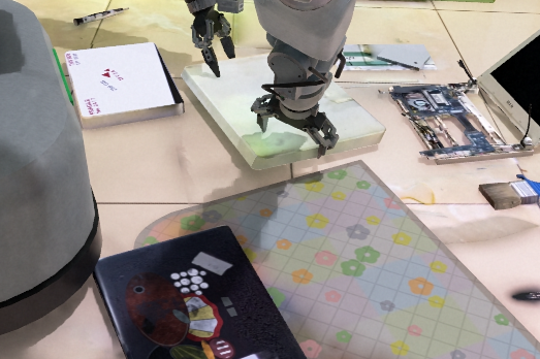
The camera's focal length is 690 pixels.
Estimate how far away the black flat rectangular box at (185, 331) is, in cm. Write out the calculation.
Physical size ≈ 19.2 cm
Edge pixels: (125, 356), (271, 297)
Apparent size = √((271 - 125)² + (356 - 297)²) = 157 px
Depth = focal length · physical size / apparent size = 690 · 19.2 / 157 = 84.4 cm
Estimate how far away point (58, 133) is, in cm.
77.9
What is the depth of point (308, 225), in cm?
103.9
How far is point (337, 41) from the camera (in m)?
0.771
